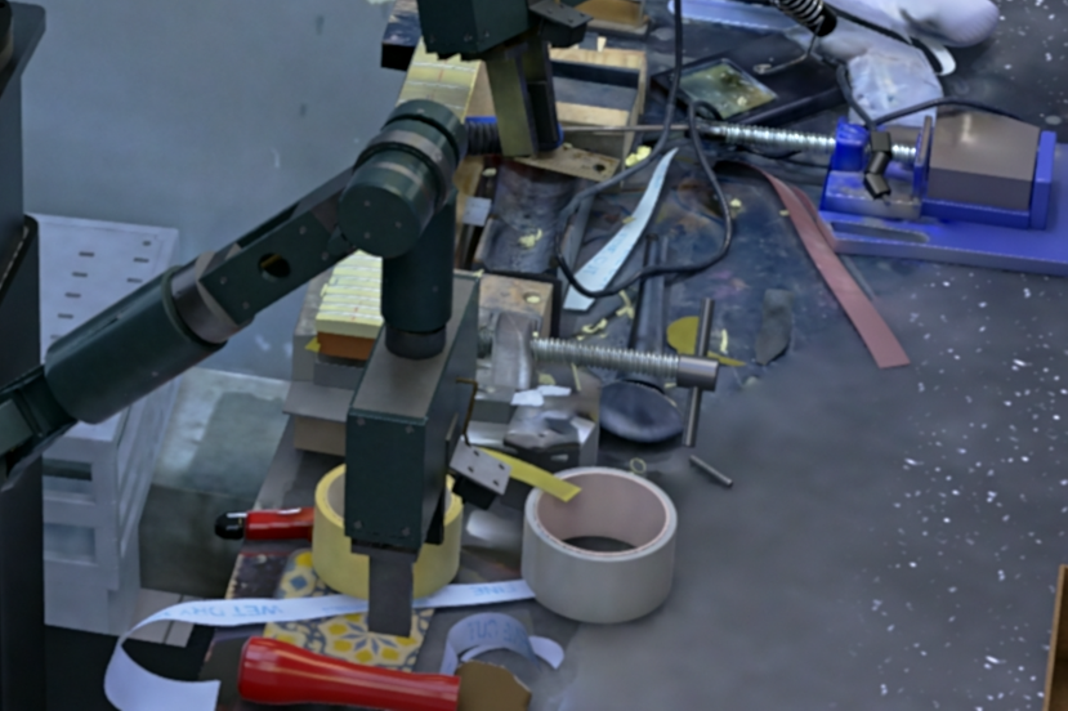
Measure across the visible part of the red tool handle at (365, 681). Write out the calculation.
Physical span ≈ 13.0 cm
Opposite edges: (239, 667), (459, 692)
Span in the image = √((459 - 239)² + (692 - 667)²) = 221 px
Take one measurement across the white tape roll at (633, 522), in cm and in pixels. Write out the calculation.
Physical span ≈ 9.2 cm
Opposite edges: (523, 540), (673, 550)
Span in the image = √((673 - 523)² + (550 - 540)²) = 150 px
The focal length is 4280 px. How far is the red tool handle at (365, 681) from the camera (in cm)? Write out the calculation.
Distance = focal length · physical span / span in the image = 4280 · 13.0 / 221 = 251.8 cm
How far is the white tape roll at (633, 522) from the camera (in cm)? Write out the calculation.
Distance = focal length · physical span / span in the image = 4280 · 9.2 / 150 = 262.5 cm
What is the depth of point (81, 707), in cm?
337.5
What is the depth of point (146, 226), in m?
3.88
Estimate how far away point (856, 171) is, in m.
2.99
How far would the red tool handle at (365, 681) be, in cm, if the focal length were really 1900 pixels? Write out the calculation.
Distance = focal length · physical span / span in the image = 1900 · 13.0 / 221 = 111.8 cm
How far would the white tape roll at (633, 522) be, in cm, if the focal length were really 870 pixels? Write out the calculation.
Distance = focal length · physical span / span in the image = 870 · 9.2 / 150 = 53.4 cm
